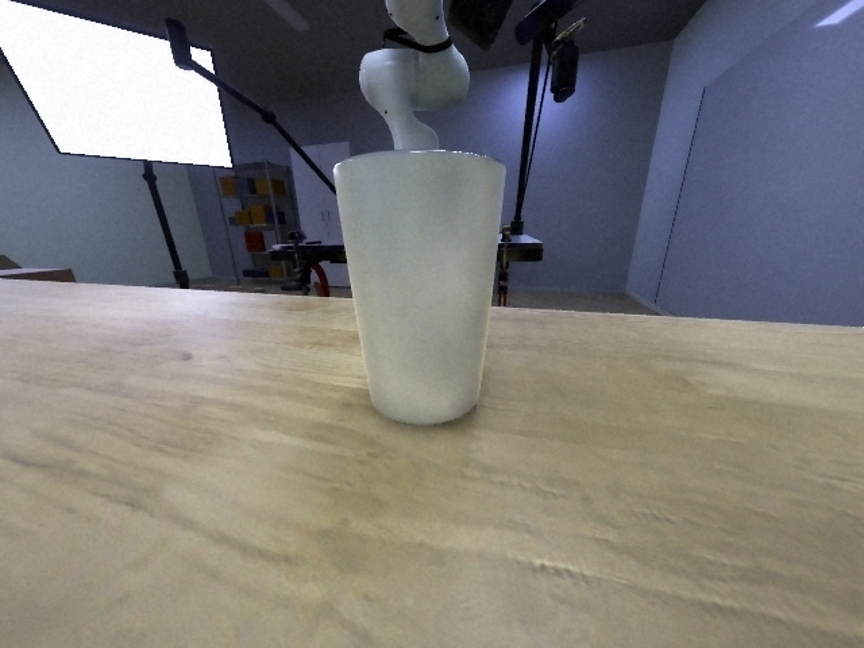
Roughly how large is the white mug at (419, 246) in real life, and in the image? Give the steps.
Real size ~ 12.5 cm
Opposite edges: (419, 148), (419, 425)
Size in pixels = 425 - 148 = 277 px
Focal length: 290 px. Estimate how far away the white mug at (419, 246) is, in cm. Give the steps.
Depth = focal length * real size / size in pixels = 290 * 12.5 / 277 = 13.1 cm
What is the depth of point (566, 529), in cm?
9.9
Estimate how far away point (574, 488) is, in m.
0.12
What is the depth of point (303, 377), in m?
0.21
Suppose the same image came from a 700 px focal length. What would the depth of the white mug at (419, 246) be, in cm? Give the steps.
Depth = focal length * real size / size in pixels = 700 * 12.5 / 277 = 31.6 cm
